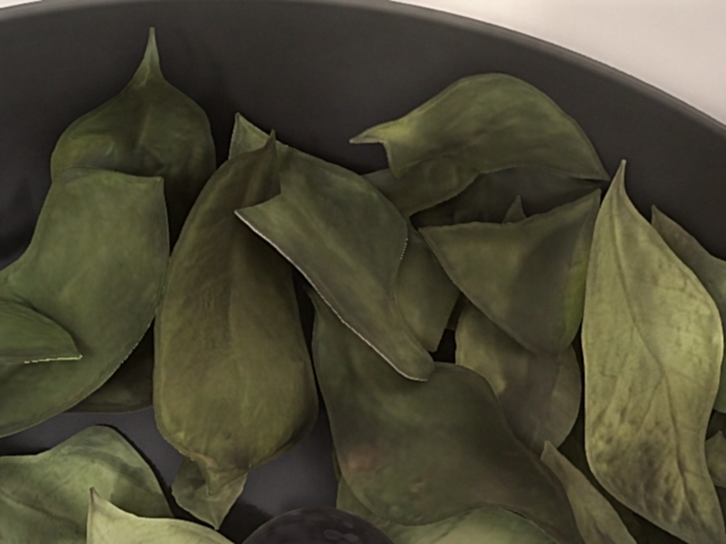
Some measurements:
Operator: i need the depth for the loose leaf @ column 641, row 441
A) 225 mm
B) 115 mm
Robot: B
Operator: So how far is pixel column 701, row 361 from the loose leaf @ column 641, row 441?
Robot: 14 mm.
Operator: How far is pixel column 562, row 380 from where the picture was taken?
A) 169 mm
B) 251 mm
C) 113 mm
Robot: C
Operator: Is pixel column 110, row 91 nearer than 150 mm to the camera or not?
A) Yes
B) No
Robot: A
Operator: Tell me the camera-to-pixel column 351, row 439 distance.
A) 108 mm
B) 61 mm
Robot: A
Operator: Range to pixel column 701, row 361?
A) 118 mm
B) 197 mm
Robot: A
